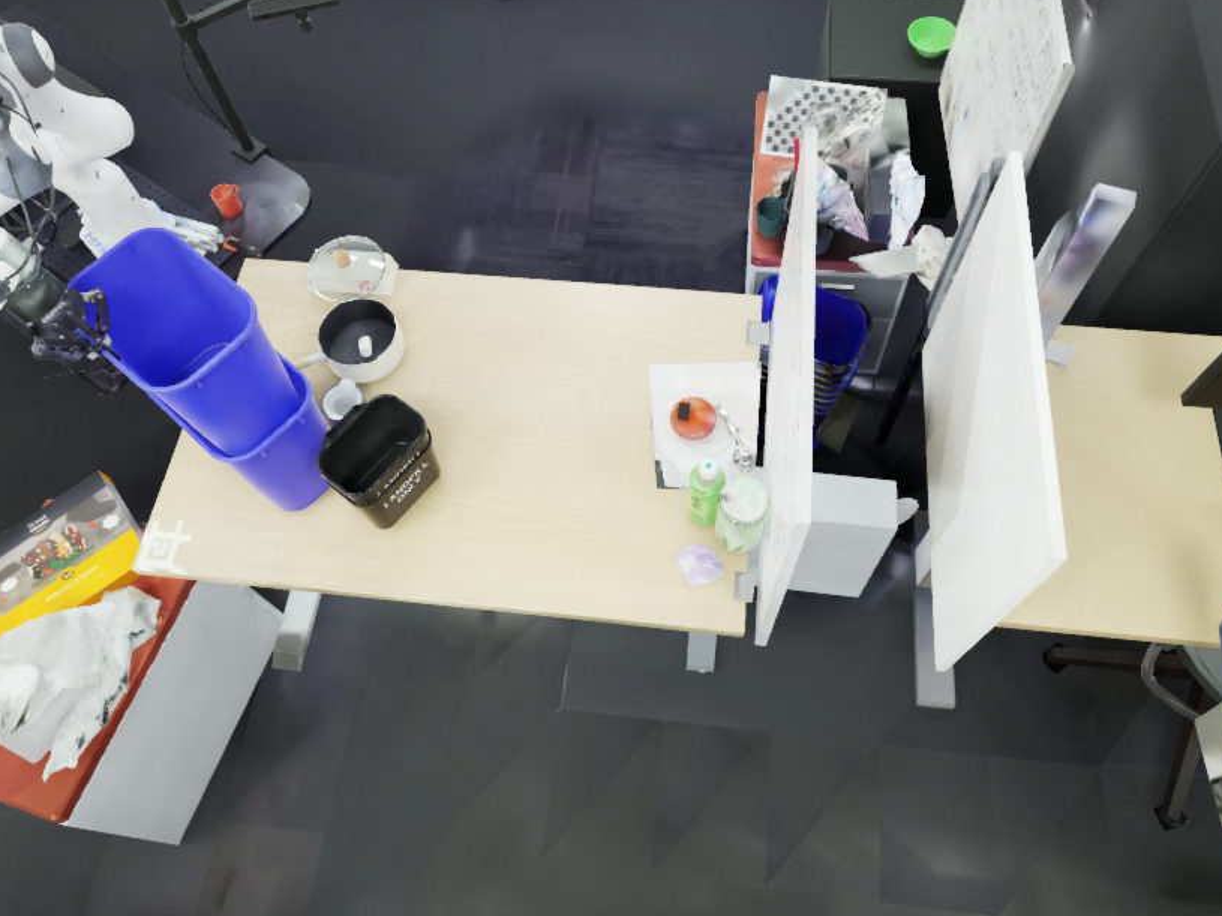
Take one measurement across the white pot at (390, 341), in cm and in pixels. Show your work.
Real size ≈ 17.8 cm
Opposite edges: (321, 321), (389, 373)
Size in the image = sqrt((389 - 321)^2 + (373 - 321)^2) = 86 px
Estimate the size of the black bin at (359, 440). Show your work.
Real size ≈ 21.0 cm
Opposite edges: (332, 484), (410, 406)
Size in the image = sqrt((410 - 332)^2 + (484 - 406)^2) = 110 px
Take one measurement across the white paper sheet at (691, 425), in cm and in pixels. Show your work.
Real size ≈ 21.2 cm
Opposite edges: (650, 427), (756, 424)
Size in the image = sqrt((756 - 650)^2 + (427 - 424)^2) = 106 px
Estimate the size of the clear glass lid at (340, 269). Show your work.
Real size ≈ 16.8 cm
Opposite edges: (307, 277), (385, 260)
Size in the image = sqrt((385 - 307)^2 + (277 - 260)^2) = 80 px
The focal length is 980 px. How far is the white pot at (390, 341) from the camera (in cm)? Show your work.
Distance = focal length * real size / size in the image = 980 * 17.8 / 86 = 202.8 cm
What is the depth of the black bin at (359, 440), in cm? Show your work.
Distance = focal length * real size / size in the image = 980 * 21.0 / 110 = 187.1 cm
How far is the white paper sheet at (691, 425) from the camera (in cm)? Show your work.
Distance = focal length * real size / size in the image = 980 * 21.2 / 106 = 196.0 cm
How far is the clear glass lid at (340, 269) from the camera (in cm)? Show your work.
Distance = focal length * real size / size in the image = 980 * 16.8 / 80 = 205.8 cm
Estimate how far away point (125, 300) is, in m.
1.587
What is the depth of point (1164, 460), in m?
1.896
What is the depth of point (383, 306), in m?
2.064
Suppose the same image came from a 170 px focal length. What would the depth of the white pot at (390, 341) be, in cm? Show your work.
Distance = focal length * real size / size in the image = 170 * 17.8 / 86 = 35.2 cm
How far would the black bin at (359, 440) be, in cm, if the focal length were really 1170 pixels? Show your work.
Distance = focal length * real size / size in the image = 1170 * 21.0 / 110 = 223.4 cm
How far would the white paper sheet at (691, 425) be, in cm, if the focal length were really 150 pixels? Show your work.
Distance = focal length * real size / size in the image = 150 * 21.2 / 106 = 30.0 cm
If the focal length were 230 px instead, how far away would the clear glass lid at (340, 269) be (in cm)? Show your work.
Distance = focal length * real size / size in the image = 230 * 16.8 / 80 = 48.3 cm
